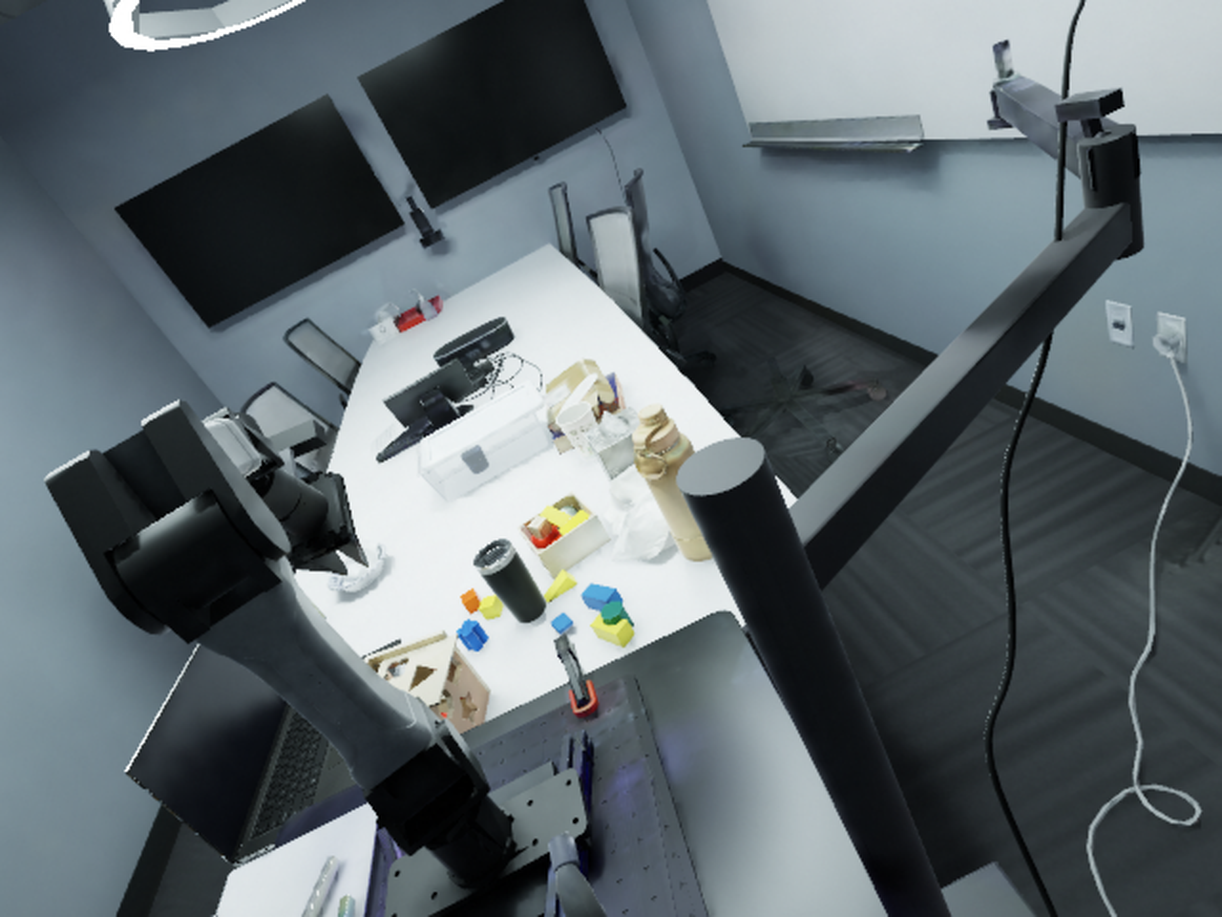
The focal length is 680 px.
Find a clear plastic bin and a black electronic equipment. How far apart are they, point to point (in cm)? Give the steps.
Clear plastic bin: pixel (495, 461), depth ≈ 169.2 cm
Black electronic equipment: pixel (426, 396), depth ≈ 209.0 cm
Difference across the image ≈ 34.2 cm
Depth difference = 209.0 − 169.2 = 39.8 cm
Distance = √(difference across the image² + depth difference²) = √(34.2² + 39.8²) = 52.5 cm
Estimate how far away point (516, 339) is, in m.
2.683
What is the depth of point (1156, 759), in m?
1.221
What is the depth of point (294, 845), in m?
0.764
